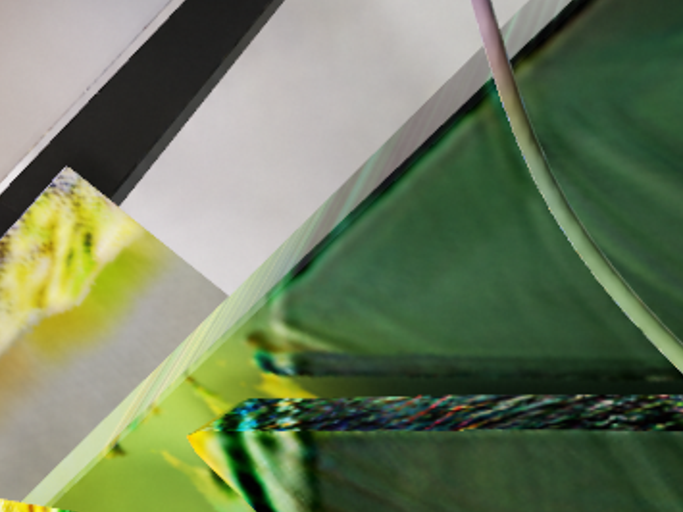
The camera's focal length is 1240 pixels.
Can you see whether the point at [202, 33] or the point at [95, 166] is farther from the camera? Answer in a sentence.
For the point at [202, 33] versus the point at [95, 166], the deeper object is the point at [202, 33].

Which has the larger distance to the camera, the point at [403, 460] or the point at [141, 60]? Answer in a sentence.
Depth comparison of the point at [403, 460] and the point at [141, 60]: the farther is the point at [141, 60].

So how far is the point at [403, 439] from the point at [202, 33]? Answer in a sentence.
The real-world distance between the point at [403, 439] and the point at [202, 33] is approximately 21.5 inches.

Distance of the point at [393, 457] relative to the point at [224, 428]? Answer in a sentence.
The distance of the point at [224, 428] from the point at [393, 457] is about 1.1 inches.

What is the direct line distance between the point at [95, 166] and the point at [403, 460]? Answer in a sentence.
The distance separating the point at [95, 166] and the point at [403, 460] is roughly 17.0 inches.

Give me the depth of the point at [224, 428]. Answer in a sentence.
Relative to the camera, the point at [224, 428] sits at a depth of 7.9 inches.

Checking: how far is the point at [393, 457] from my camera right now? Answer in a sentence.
From the viewpoint of this photo, the point at [393, 457] is 7.6 inches away.

